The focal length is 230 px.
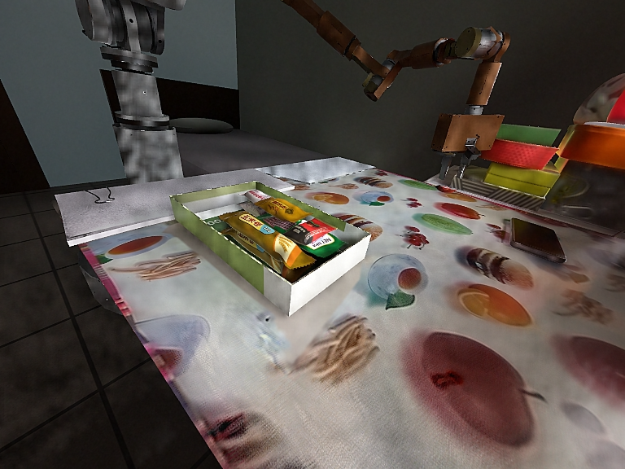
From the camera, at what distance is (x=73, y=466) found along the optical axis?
1.975 feet

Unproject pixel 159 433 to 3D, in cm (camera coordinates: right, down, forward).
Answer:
(-45.4, 58.9, 67.8)

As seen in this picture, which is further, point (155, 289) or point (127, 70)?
point (127, 70)

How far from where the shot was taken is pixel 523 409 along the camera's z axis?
0.576 feet

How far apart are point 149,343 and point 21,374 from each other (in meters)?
1.08

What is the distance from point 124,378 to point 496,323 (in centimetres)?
108.2

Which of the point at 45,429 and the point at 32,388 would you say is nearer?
the point at 45,429

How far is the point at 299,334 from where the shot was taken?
20.7 centimetres

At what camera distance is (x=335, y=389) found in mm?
171

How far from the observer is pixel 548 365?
0.697ft

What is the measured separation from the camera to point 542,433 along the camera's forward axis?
0.16 meters

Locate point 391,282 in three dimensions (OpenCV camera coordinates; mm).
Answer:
(98, 59, 286)

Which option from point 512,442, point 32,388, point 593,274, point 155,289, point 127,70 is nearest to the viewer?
point 512,442

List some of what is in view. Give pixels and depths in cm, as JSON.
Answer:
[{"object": "phone", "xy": [537, 245], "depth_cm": 41.1}, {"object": "yellow box", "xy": [517, 176], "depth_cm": 64.2}, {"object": "red black snack pack", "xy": [313, 233], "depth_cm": 27.7}, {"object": "long gold snack stick", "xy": [280, 248], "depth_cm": 24.4}, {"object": "red basket", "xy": [531, 159], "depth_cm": 59.8}]

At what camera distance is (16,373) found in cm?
76.2

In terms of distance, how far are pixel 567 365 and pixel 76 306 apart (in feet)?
4.94

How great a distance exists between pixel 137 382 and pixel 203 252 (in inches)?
32.75

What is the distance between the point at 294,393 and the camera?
165mm
